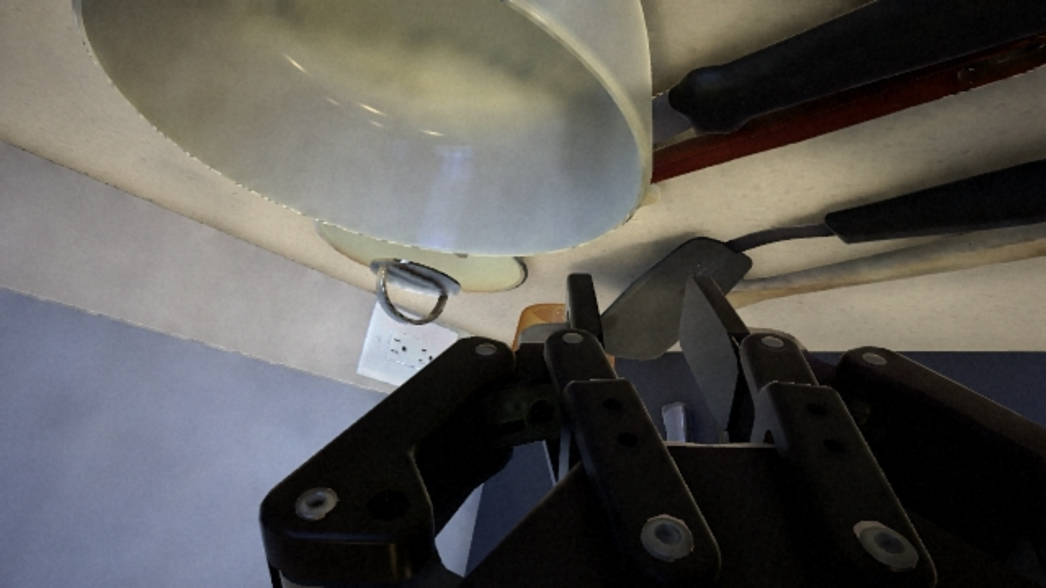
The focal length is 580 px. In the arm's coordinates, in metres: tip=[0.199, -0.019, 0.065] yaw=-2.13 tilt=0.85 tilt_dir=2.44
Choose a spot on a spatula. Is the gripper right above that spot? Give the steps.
Spatula: pixel (1012, 195)
Where the gripper would land: (675, 9)
Error right in the picture ≈ 0.150 m
Error up in the picture ≈ -0.048 m
Picture right, in the arm's axes = (cos(yaw), sin(yaw)) = (cos(-2.13), sin(-2.13)) = (-0.531, -0.848)
Picture up, in the arm's axes = (-sin(yaw), cos(yaw)) = (0.848, -0.531)
Move = error right * picture right + error up * picture up = 0.150 * (-0.531, -0.848) + (-0.048) * (0.848, -0.531) = (-0.120, -0.102) m
New position = tip + move = (0.199, -0.019) + (-0.120, -0.102) = (0.079, -0.121) m
Distance to move = sqrt((-0.120)^2 + (-0.102)^2) = 0.157 m
Lined up (within 0.02 m)? 0.157 >= 0.02, so no
